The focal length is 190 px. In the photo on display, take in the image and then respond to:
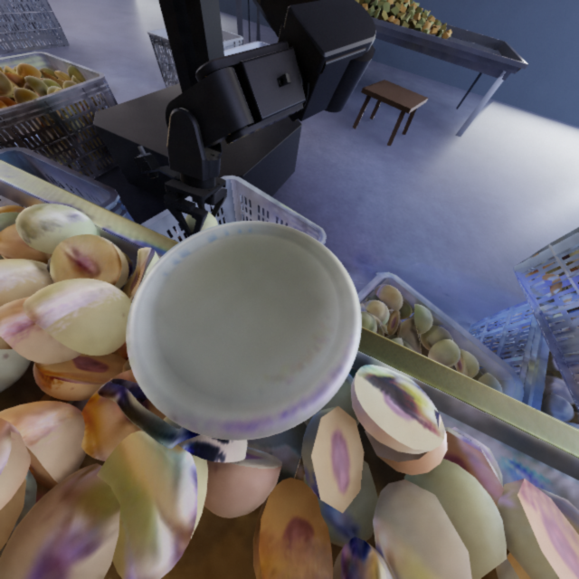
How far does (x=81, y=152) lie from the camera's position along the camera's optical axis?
0.795 m

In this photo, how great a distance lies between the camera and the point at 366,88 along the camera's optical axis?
1306mm

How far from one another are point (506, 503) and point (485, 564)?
0.139 ft

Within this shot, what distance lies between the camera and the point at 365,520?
0.468ft

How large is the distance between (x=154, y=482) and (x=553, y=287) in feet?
2.548

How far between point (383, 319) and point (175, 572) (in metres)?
0.412

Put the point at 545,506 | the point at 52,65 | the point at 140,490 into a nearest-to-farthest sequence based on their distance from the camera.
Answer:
1. the point at 140,490
2. the point at 545,506
3. the point at 52,65

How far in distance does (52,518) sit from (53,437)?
0.127 ft

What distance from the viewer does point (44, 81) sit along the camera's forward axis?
0.700 meters

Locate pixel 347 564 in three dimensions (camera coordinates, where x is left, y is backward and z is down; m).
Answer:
(-0.040, -0.133, 0.187)

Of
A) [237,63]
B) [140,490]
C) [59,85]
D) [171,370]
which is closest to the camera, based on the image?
[171,370]

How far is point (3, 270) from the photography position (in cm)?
17.2

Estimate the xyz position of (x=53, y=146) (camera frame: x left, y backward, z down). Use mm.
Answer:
(884, -730, -538)

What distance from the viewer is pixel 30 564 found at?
90mm

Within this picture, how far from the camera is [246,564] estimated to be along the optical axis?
0.143m

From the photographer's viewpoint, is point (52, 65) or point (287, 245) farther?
point (52, 65)

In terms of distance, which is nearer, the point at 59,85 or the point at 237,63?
the point at 237,63

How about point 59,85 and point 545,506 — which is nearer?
point 545,506

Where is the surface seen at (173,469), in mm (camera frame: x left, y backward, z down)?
(66, -110, 102)

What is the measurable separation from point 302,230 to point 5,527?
1.838 feet

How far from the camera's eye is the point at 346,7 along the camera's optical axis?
12.01 inches

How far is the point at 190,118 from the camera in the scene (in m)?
0.259

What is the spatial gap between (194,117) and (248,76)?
0.089 meters
